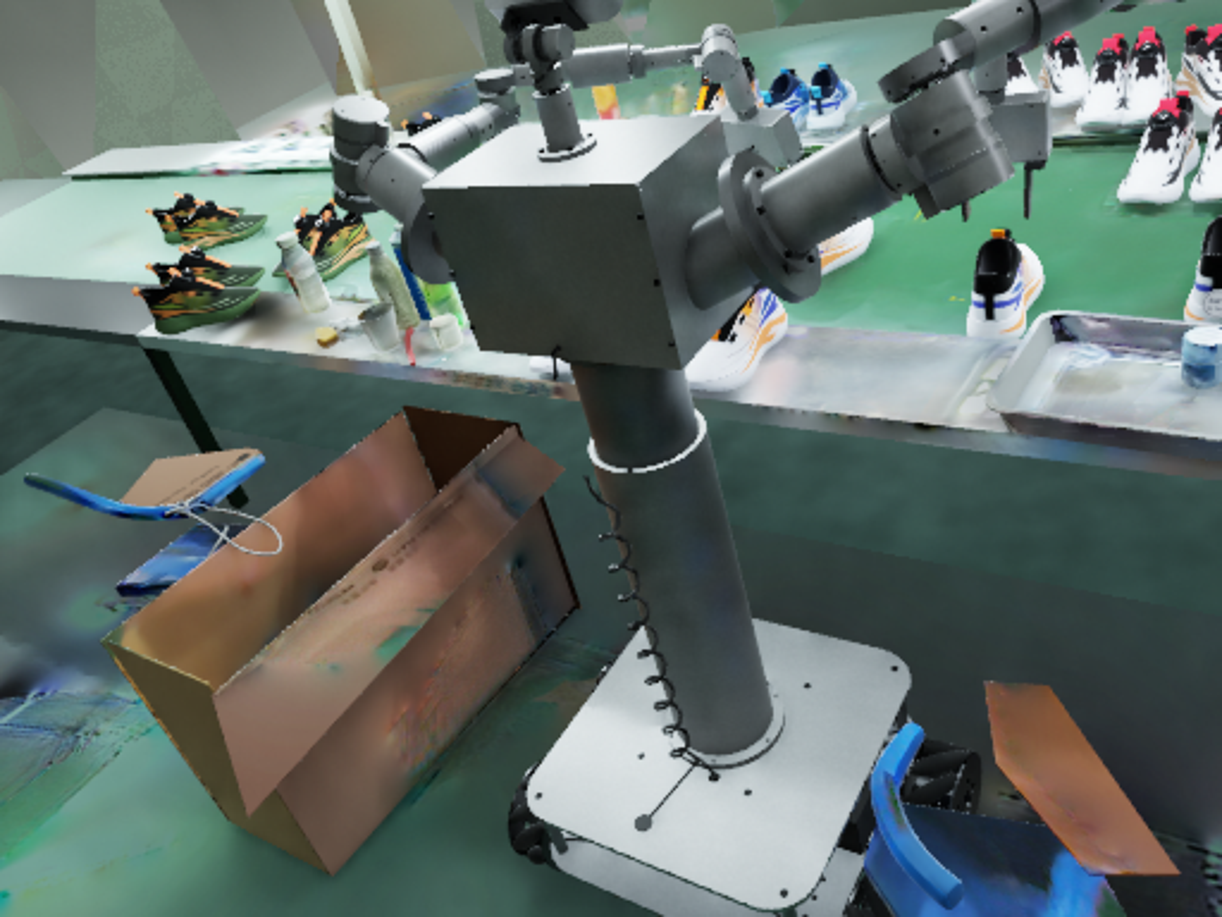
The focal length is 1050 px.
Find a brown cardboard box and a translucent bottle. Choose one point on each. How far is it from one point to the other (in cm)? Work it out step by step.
Brown cardboard box: pixel (437, 591), depth ≈ 193.5 cm
Translucent bottle: pixel (406, 318), depth ≈ 207.1 cm
Offset across the image ≈ 52.7 cm
Depth offset = 207.1 - 193.5 = 13.6 cm
Total distance = √(offset across the image² + depth offset²) = √(52.7² + 13.6²) = 54.4 cm
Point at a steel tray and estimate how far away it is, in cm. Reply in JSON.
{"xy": [1058, 388], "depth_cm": 140.2}
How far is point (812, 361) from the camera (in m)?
1.619
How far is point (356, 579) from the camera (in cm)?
188.0
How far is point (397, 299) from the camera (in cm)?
204.6
